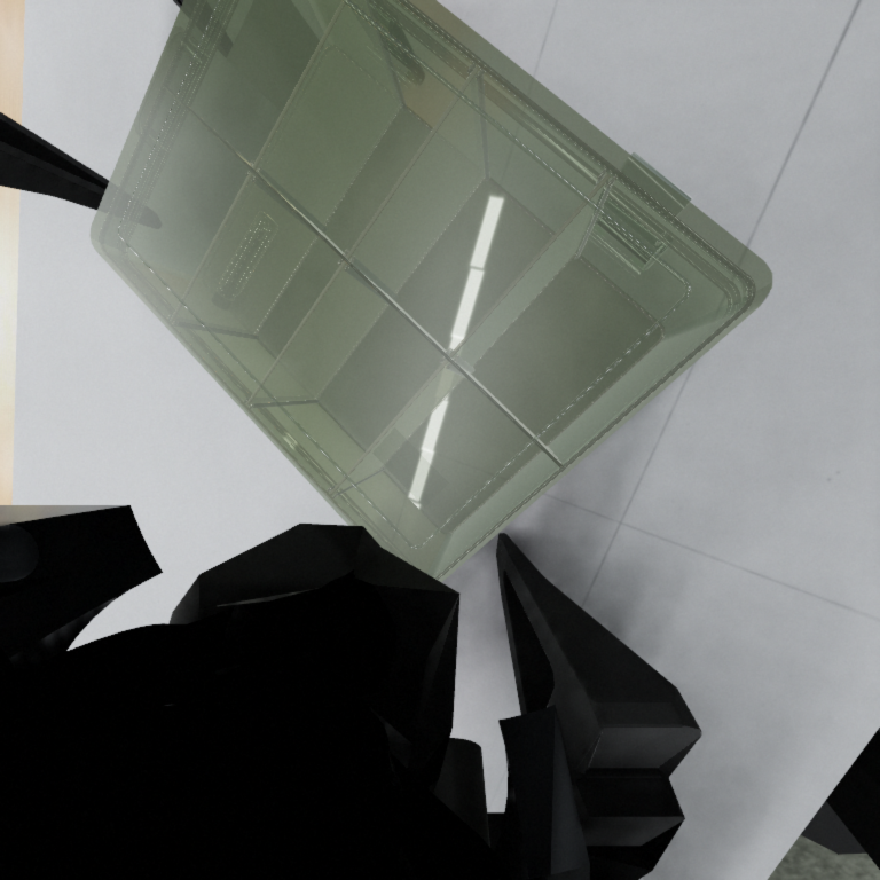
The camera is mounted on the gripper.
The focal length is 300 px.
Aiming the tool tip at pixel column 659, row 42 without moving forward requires 8 cm right and 18 cm up.
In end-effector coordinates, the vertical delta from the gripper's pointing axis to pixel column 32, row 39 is 22 cm up.
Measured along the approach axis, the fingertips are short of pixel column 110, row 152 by 13 cm.
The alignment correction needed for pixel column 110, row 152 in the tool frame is 18 cm left and 17 cm up.
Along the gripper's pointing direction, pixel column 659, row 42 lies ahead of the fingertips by 6 cm.
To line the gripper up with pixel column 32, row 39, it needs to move 23 cm left.
